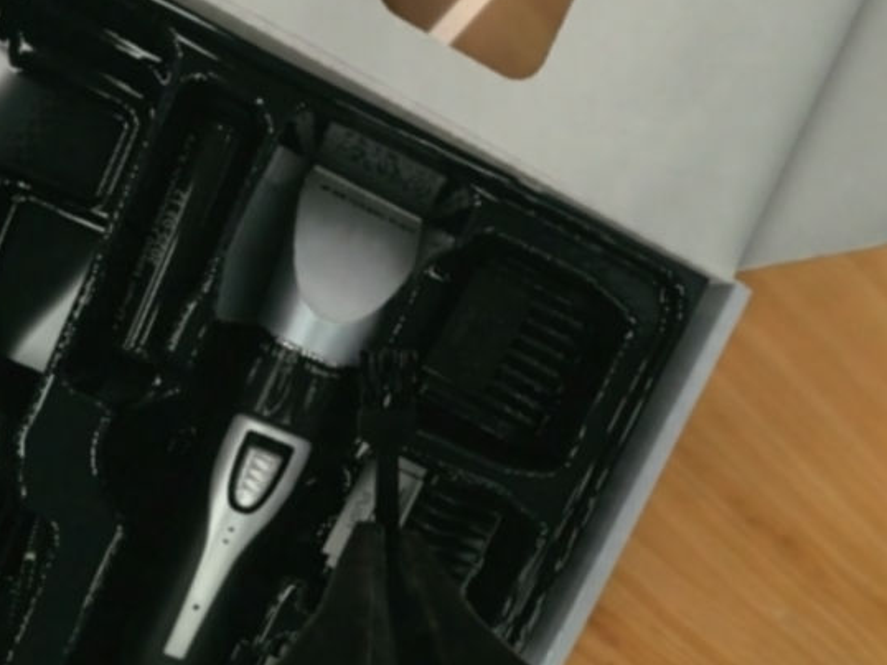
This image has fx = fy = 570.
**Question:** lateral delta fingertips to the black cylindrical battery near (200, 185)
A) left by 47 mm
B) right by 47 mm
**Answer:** A)

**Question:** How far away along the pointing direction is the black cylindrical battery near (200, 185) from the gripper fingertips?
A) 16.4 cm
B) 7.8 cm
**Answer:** B)

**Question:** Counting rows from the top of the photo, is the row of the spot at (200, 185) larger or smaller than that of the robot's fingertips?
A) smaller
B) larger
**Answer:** A)

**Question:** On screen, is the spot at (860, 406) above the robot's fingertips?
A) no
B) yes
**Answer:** B)

